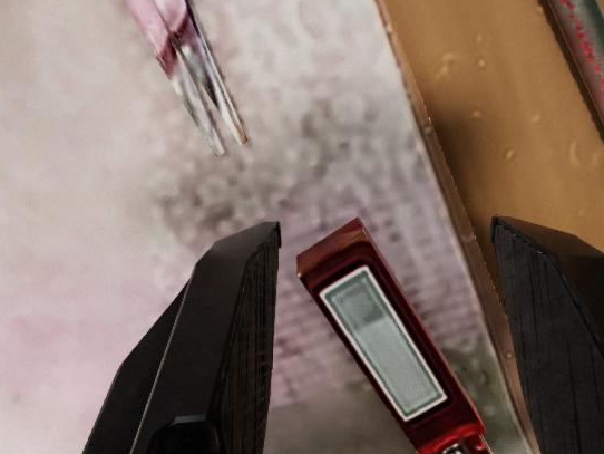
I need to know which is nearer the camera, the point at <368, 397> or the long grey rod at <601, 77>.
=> the long grey rod at <601, 77>
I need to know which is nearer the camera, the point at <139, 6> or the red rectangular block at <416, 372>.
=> the point at <139, 6>
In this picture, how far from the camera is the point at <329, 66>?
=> 12.5 cm
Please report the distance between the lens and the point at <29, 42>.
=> 12.4 cm
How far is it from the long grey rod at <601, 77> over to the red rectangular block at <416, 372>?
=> 8.1 cm
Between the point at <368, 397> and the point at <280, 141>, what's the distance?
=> 7.6 cm
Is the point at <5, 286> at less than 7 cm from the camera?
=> no
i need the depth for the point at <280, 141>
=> 13.2 cm
